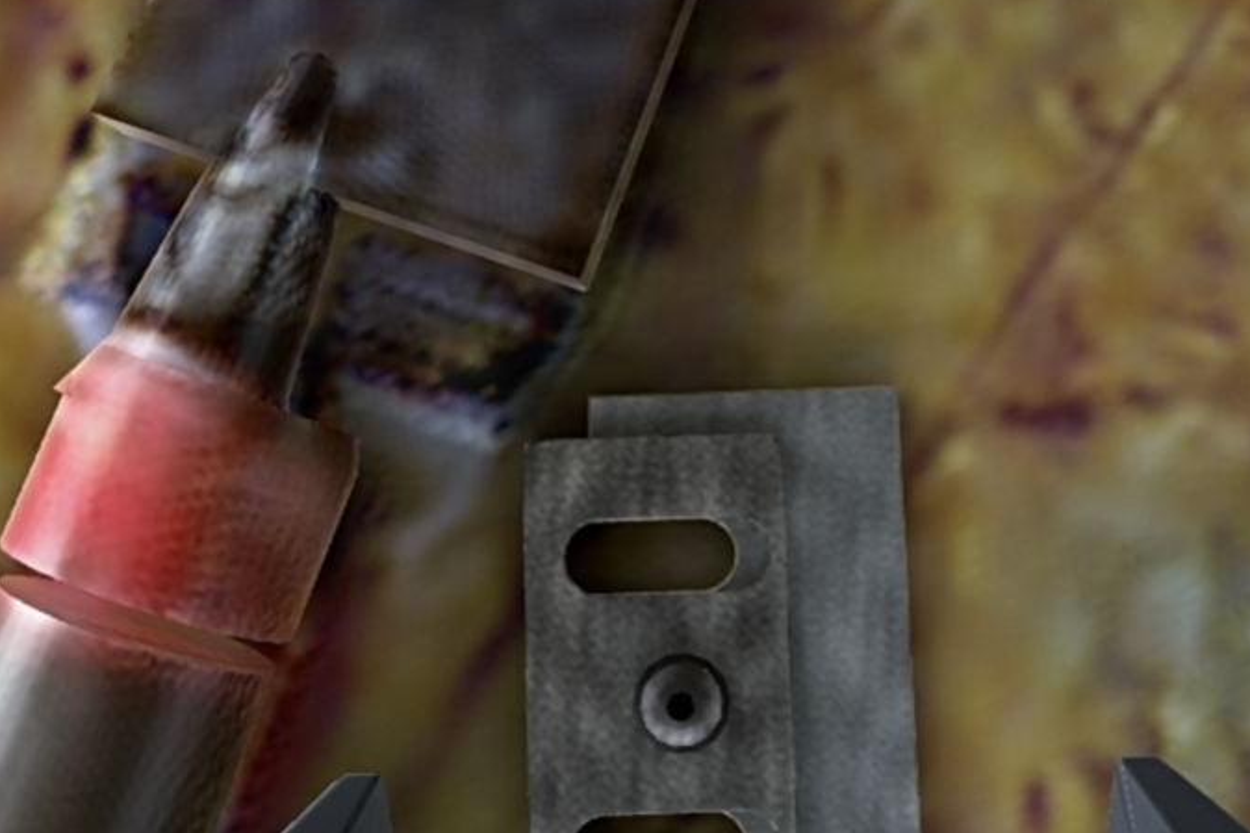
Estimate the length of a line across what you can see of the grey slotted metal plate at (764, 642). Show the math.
Real span: about 3.5 cm
Opposite edges: (525, 647), (910, 640)
Span in the image = sqrt((910 - 525)^2 + (647 - 640)^2) = 385 px
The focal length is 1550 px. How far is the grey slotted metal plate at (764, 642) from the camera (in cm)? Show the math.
Depth = focal length * real span / span in the image = 1550 * 3.5 / 385 = 14.1 cm
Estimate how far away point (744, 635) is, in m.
0.140
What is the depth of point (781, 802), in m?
0.137
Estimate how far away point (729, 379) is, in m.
0.148
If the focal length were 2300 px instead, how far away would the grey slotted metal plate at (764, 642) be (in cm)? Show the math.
Depth = focal length * real span / span in the image = 2300 * 3.5 / 385 = 20.9 cm
